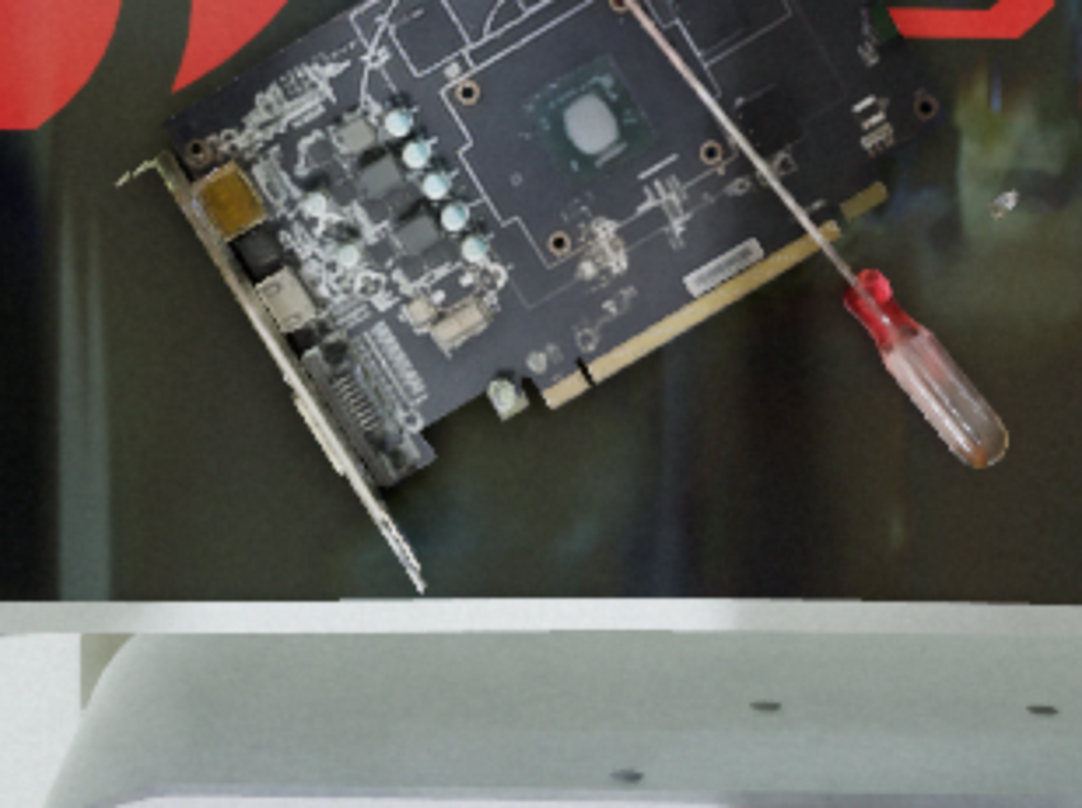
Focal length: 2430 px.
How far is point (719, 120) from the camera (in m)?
0.60
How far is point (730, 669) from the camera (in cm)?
73.5
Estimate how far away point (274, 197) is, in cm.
60.4
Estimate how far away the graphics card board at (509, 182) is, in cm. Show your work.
Actual span: about 12.3 cm
Edge pixels: (280, 365), (668, 56)
Span in the image = sqrt((668 - 280)^2 + (365 - 56)^2) = 496 px
Depth = focal length * actual span / span in the image = 2430 * 12.3 / 496 = 60.3 cm
